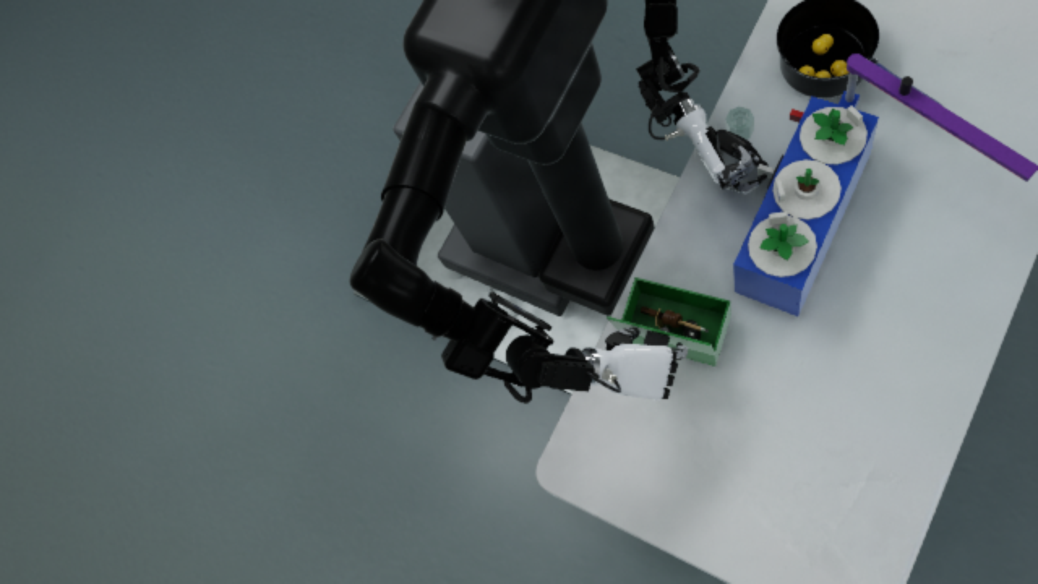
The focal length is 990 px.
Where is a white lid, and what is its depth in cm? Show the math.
Position in the image: (793, 197)
Opposite edges: (774, 189), (841, 189)
Apparent size = 841 − 774 = 67 px
Real size ≈ 10.9 cm
Depth = focal length × real size / apparent size = 990 × 10.9 / 67 = 161.1 cm
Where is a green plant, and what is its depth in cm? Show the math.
Position in the image: (832, 132)
Opposite edges: (799, 137), (867, 133)
Apparent size = √((867 − 799)² + (137 − 133)²) = 68 px
Real size ≈ 10.6 cm
Depth = focal length × real size / apparent size = 990 × 10.6 / 68 = 154.3 cm
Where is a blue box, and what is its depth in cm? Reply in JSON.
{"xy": [777, 291], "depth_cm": 160.6}
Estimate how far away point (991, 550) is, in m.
2.16
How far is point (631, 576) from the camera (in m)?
2.30
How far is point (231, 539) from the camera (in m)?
2.54
